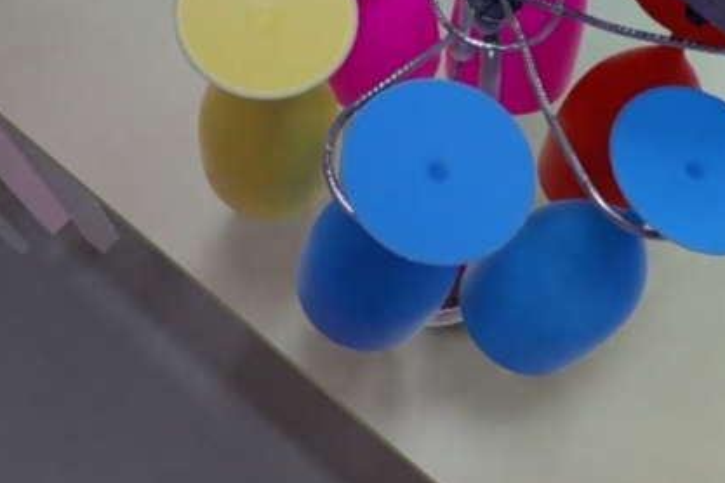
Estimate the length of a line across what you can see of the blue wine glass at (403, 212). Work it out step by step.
Real size: about 6.2 cm
Edges: (340, 149), (458, 267)
Apparent size = sqrt((458 - 340)^2 + (267 - 149)^2) = 167 px
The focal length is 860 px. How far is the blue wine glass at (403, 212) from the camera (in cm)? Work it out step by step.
Depth = focal length * real size / apparent size = 860 * 6.2 / 167 = 31.9 cm
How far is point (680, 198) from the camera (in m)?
0.333
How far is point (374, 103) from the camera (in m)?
0.326
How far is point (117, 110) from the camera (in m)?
0.701
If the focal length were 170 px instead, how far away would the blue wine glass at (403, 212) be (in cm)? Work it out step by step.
Depth = focal length * real size / apparent size = 170 * 6.2 / 167 = 6.3 cm
